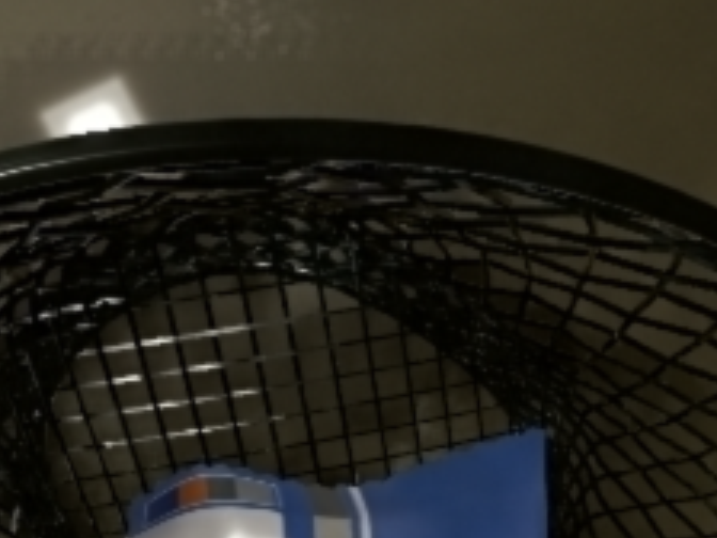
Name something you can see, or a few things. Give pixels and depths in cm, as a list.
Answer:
- black mesh basket [91, 164]: 4.7 cm

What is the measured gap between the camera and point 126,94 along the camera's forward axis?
0.153m

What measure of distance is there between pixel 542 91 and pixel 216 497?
9.9 centimetres

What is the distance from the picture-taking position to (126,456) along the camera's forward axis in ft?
0.564

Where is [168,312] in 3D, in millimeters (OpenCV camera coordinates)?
(-37, 8, 162)

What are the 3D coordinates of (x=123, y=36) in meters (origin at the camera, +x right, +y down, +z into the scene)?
(-0.044, -0.044, 0.150)

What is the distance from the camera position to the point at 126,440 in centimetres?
16.7

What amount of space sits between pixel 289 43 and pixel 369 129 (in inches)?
4.33

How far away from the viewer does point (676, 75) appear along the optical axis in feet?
0.545

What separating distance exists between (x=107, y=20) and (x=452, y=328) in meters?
0.091

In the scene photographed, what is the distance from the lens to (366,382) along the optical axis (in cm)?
17.5

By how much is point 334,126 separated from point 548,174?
0.015m

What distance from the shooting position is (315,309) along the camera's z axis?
169mm

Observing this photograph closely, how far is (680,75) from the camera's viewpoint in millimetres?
166

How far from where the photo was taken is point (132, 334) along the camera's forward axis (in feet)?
0.532
